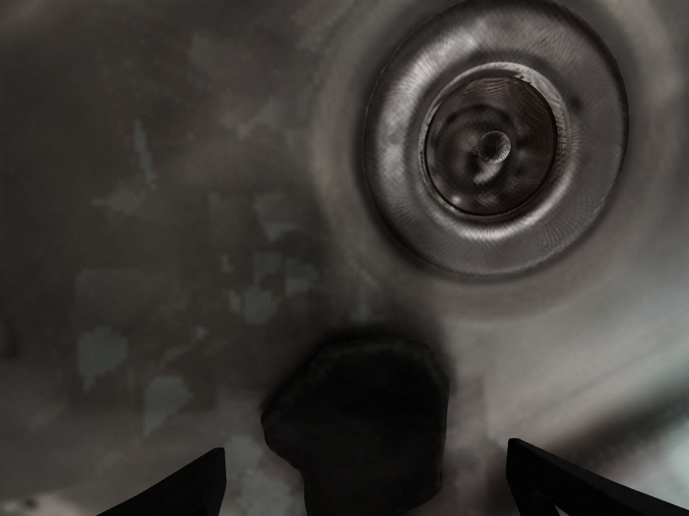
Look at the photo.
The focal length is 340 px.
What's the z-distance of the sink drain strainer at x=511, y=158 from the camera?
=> Approximately 13.4 cm.
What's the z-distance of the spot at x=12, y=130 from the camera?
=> Approximately 10.5 cm.
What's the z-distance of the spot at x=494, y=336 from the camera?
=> Approximately 13.0 cm.
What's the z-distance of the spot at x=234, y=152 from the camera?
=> Approximately 11.1 cm.
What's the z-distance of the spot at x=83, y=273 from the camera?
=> Approximately 11.7 cm.
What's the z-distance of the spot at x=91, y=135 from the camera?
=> Approximately 10.7 cm.
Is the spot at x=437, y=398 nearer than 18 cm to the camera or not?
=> Yes.
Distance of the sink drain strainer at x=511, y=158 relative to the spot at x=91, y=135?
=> I get 14.9 cm.
